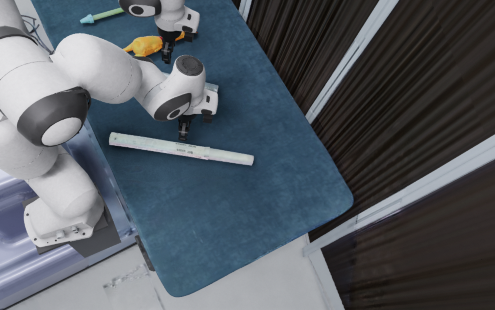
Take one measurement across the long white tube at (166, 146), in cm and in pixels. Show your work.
Physical size: about 48.2 cm
Edges: (109, 138), (253, 160)
Size in pixels = sqrt((253 - 109)^2 + (160 - 138)^2) = 146 px
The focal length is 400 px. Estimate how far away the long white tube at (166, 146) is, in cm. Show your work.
Distance from the camera = focal length * physical size / size in pixels = 400 * 48.2 / 146 = 132.1 cm
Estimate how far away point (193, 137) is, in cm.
141.5
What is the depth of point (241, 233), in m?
1.312
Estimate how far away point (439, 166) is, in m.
1.032
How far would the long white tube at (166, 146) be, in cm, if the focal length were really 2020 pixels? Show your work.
Distance from the camera = focal length * physical size / size in pixels = 2020 * 48.2 / 146 = 666.9 cm
